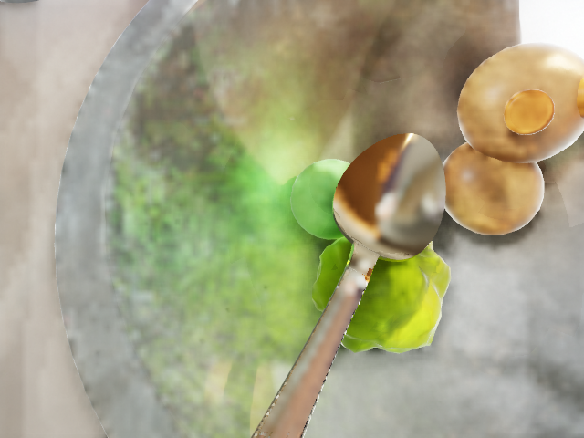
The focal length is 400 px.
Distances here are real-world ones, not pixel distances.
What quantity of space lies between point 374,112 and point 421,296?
0.071m

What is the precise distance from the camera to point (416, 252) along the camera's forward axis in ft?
0.361

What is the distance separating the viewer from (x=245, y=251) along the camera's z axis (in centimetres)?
13.1

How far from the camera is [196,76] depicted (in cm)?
11.1

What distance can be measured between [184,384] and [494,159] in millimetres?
102

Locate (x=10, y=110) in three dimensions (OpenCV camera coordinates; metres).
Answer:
(-0.068, -0.026, 0.096)

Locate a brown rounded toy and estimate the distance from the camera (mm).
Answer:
(506,121), 100 mm

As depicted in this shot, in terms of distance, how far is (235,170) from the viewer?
0.433 feet

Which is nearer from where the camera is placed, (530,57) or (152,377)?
(152,377)

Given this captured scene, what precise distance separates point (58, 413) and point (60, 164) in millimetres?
53

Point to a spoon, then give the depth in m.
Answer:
(377, 183), 0.125 m

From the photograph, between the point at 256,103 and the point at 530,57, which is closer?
the point at 530,57

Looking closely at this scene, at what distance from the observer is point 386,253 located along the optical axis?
0.109 metres

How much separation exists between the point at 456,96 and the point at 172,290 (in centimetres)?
11.4

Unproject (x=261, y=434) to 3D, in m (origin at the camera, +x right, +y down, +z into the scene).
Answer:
(-0.005, 0.037, 0.069)

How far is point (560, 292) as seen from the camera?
119 millimetres

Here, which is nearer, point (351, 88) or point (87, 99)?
point (87, 99)

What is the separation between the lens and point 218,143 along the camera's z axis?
126 millimetres

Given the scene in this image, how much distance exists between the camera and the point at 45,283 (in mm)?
84
